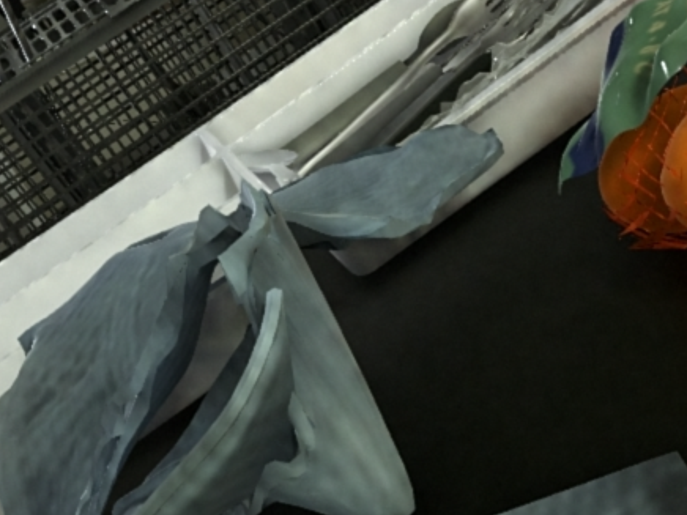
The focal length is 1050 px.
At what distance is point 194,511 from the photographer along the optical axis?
0.240 meters

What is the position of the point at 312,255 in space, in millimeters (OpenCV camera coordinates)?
(-15, -1, 516)

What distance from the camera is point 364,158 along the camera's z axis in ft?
1.407

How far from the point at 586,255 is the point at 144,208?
0.979ft

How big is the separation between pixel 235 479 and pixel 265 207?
0.070m

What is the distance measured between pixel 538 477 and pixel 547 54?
0.206 m

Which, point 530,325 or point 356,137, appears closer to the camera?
point 530,325

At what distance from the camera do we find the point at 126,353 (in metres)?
0.387

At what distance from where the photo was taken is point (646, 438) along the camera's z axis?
0.905 ft

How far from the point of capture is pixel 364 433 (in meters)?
0.274

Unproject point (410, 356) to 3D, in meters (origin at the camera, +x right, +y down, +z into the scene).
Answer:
(0.024, 0.036, 0.381)

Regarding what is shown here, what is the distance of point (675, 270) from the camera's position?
13.07 inches

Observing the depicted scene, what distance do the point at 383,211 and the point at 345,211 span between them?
14 millimetres

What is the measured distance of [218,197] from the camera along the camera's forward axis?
23.57 inches

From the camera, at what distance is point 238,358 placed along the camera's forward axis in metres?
0.343
